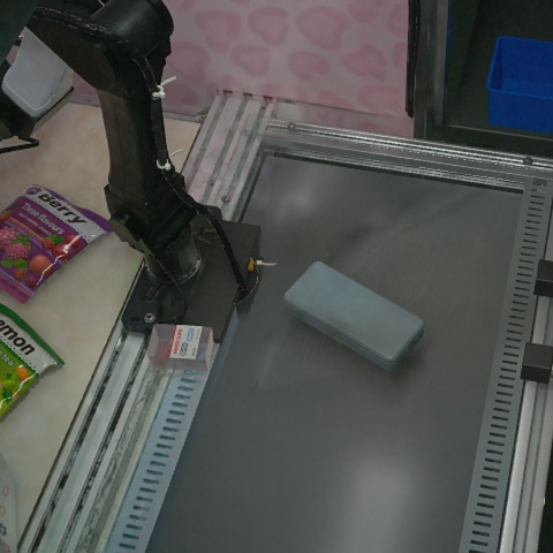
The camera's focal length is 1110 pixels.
- The grey case — real length?
(a) 0.11 m
(b) 0.25 m
(c) 0.17 m
- c
- What's the camera's distance to the grey case?
(a) 0.83 m
(b) 1.32 m
(c) 0.32 m
(d) 0.52 m
- b
- Tell me the width of the grey case in the real world.
(a) 0.02 m
(b) 0.03 m
(c) 0.07 m
(d) 0.01 m
- c
